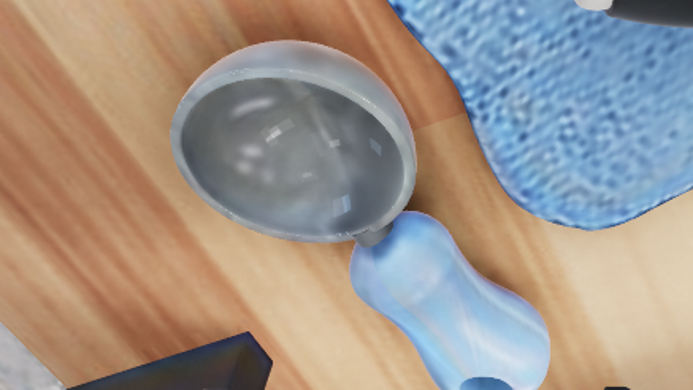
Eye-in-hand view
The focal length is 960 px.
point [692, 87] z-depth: 14.0cm
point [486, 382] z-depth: 17.7cm
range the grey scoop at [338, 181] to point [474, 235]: 2.9cm
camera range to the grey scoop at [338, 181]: 16.0cm
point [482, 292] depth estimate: 16.3cm
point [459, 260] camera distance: 15.9cm
